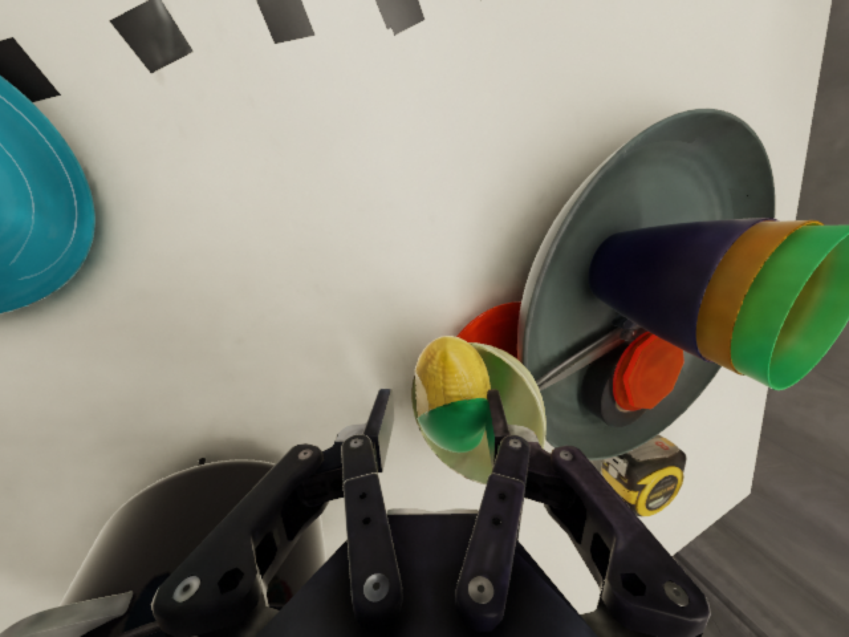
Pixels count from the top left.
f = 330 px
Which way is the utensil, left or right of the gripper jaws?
Right, that's it.
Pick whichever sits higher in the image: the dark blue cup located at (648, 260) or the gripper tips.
The dark blue cup located at (648, 260) is higher in the image.
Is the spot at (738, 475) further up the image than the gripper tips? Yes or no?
No.
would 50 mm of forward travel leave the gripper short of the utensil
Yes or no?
Yes.
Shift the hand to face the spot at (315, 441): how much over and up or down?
You'd go 80 mm to the left and 45 mm down.
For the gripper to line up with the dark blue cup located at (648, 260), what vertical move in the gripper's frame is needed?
Looks like 70 mm up.
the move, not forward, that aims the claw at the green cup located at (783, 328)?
191 mm to the right and 35 mm up.
